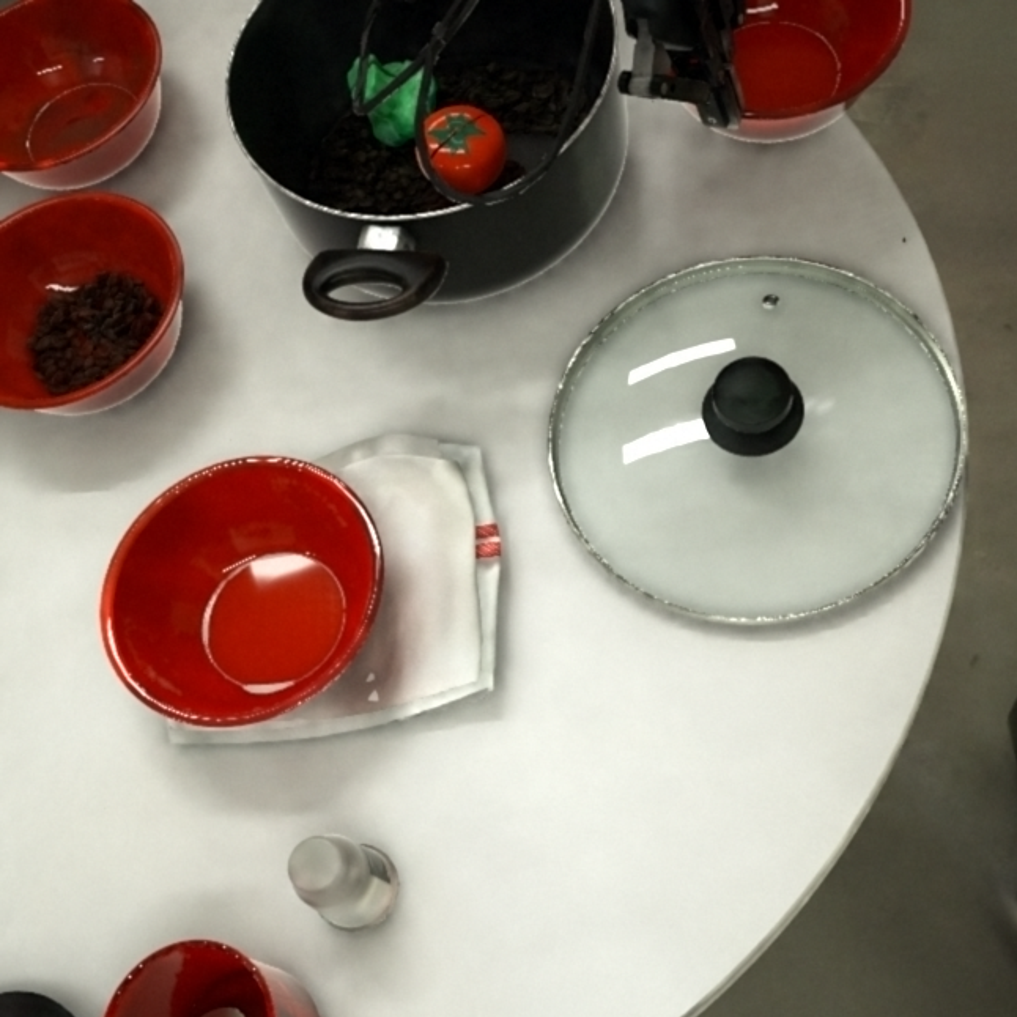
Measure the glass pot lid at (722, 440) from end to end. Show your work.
Real span ≈ 24.5 cm
Edge pixels: (547, 440), (966, 440)
Apparent span = 966 - 547 = 419 px
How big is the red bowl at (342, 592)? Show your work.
Real span ≈ 16.3 cm
Edge pixels: (136, 697), (347, 486)
Apparent span = √((347 - 136)² + (697 - 486)²) = 298 px
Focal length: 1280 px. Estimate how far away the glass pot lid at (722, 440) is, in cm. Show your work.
Distance from the camera = focal length × real span / apparent span = 1280 × 24.5 / 419 = 74.8 cm
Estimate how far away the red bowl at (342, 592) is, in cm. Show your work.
Distance from the camera = focal length × real span / apparent span = 1280 × 16.3 / 298 = 70.0 cm
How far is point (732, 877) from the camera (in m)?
0.677
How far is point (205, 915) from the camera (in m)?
0.705
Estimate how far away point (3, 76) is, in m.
0.930
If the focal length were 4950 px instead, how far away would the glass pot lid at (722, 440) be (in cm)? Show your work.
Distance from the camera = focal length × real span / apparent span = 4950 × 24.5 / 419 = 289.4 cm
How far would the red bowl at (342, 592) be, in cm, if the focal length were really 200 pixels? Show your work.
Distance from the camera = focal length × real span / apparent span = 200 × 16.3 / 298 = 10.9 cm
